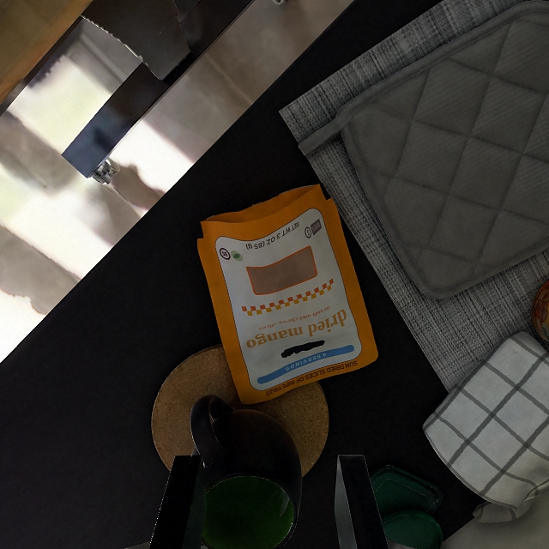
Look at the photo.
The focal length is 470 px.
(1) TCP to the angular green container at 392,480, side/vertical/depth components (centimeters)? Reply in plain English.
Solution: About 13.1 cm to the right, 30.9 cm down and 29.3 cm forward.
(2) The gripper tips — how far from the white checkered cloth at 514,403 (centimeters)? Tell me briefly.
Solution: 41.3 cm away.
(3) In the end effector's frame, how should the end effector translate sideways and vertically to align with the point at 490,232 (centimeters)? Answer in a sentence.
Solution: In the gripper frame, pointing the fingers straight at the point at 490,232 calls for a shift of 20.4 cm to the right and 3.3 cm down.
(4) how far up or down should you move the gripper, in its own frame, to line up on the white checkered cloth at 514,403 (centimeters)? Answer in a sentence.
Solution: For the arm to point straight at the white checkered cloth at 514,403, its up/down shift in the gripper's own frame is 19.3 cm down.
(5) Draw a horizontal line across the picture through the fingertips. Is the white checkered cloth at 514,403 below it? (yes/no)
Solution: No.
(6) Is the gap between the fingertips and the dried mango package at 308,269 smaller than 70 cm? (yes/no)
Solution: Yes.
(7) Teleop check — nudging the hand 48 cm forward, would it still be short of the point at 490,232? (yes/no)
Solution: No.
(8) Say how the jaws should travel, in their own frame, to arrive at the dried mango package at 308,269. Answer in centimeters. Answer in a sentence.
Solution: The fingertips will meet the dried mango package at 308,269 after a gripper-frame move of 3.1 cm to the right, 5.4 cm down and 28.5 cm forward.
